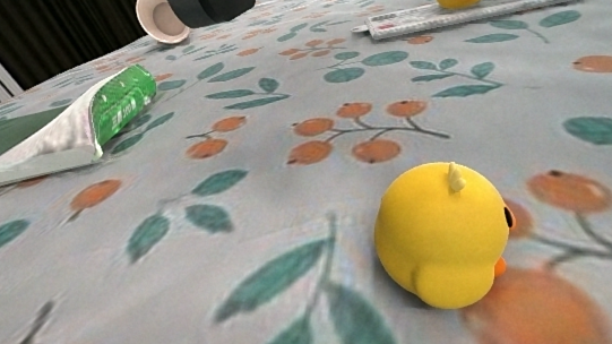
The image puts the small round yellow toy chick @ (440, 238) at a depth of 0.06m.
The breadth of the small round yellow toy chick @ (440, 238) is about 0.04m.
